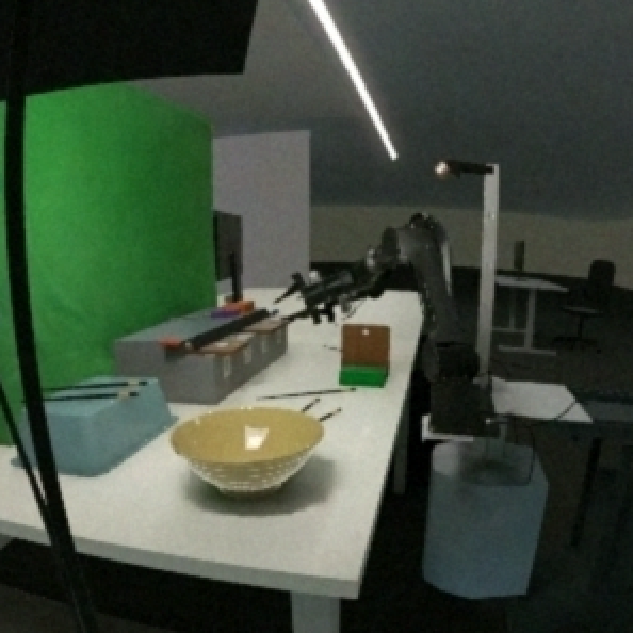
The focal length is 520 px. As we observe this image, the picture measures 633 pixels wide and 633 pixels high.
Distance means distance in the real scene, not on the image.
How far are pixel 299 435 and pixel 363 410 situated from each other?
1.050ft

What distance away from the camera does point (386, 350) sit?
1278 millimetres

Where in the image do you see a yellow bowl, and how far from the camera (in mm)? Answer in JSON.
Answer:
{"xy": [263, 450], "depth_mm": 791}

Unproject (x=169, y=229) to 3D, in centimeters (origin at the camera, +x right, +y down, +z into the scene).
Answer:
(-43.0, -27.0, 150.8)

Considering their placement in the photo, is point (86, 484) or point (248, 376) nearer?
point (86, 484)

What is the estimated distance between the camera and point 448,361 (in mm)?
913

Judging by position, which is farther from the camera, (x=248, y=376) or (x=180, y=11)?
(x=248, y=376)

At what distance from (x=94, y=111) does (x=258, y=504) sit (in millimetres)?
986

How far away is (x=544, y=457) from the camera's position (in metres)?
2.603

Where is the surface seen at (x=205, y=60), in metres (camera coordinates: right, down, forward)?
(-0.089, -0.212, 0.390)

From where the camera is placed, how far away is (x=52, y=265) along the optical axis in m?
1.021

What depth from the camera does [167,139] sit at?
1459 millimetres

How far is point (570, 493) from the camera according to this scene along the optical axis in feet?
7.109

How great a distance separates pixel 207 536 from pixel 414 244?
671 mm

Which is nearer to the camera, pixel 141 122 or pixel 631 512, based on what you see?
pixel 631 512

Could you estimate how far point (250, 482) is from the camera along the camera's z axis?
645 mm

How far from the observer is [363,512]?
0.645 m

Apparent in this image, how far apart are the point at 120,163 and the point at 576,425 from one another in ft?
4.116
